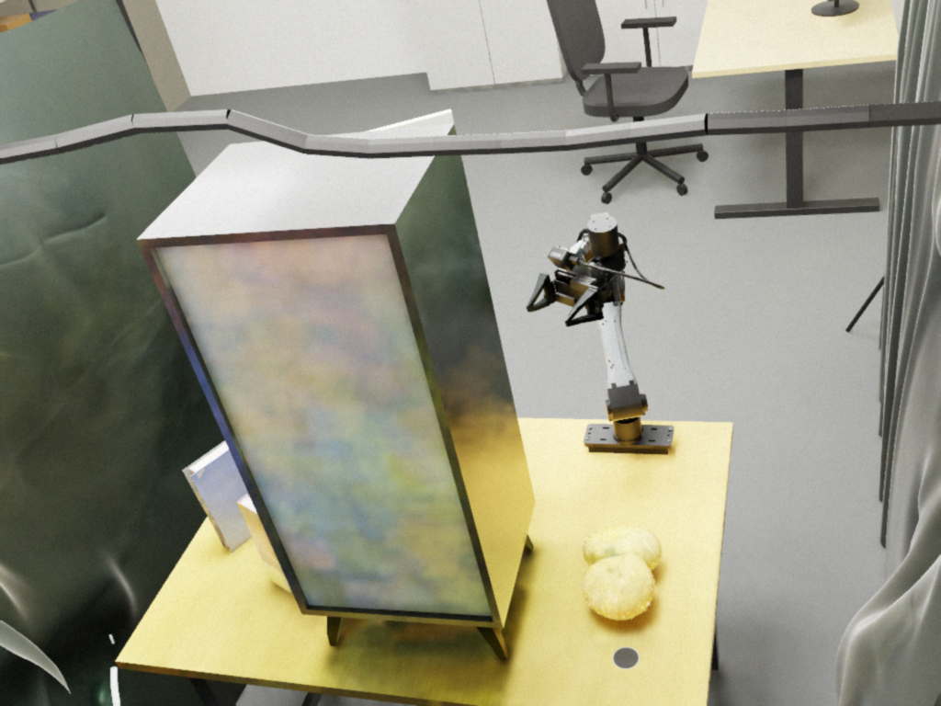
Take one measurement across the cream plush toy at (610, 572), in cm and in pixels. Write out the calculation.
Real size ≈ 12.2 cm
Opposite edges: (586, 572), (651, 572)
Size in the image = 651 - 586 = 65 px
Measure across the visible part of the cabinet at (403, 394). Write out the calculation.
Real size ≈ 50.0 cm
Opposite edges: (222, 433), (507, 372)
Size in the image = √((507 - 222)² + (433 - 372)²) = 291 px
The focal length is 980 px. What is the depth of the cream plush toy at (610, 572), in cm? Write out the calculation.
Depth = focal length · real size / size in the image = 980 · 12.2 / 65 = 183.9 cm
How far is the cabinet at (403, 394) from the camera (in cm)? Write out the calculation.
Depth = focal length · real size / size in the image = 980 · 50.0 / 291 = 168.4 cm
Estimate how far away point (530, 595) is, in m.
1.936
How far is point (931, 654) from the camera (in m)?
1.043
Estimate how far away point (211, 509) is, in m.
2.124
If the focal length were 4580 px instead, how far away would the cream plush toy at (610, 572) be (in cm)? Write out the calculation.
Depth = focal length · real size / size in the image = 4580 · 12.2 / 65 = 859.6 cm
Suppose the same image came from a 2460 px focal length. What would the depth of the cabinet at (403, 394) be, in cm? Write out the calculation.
Depth = focal length · real size / size in the image = 2460 · 50.0 / 291 = 422.7 cm
